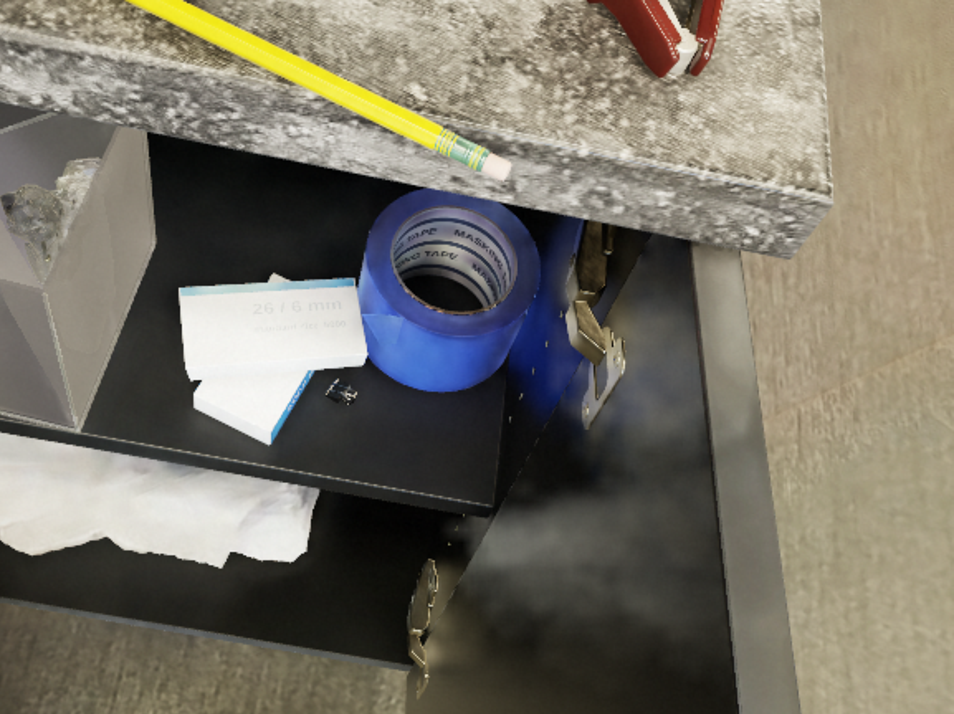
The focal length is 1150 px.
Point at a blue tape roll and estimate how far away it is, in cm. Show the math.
Position in the image: (402, 334)
Edges: (360, 276), (528, 309)
Apparent span = √((528 - 360)² + (309 - 276)²) = 171 px
Actual span ≈ 10.5 cm
Distance from the camera = focal length · actual span / apparent span = 1150 · 10.5 / 171 = 70.6 cm
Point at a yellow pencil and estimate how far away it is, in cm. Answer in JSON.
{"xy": [407, 119], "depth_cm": 35.2}
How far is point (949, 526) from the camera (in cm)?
132.1
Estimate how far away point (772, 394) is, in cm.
136.9
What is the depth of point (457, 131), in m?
0.368
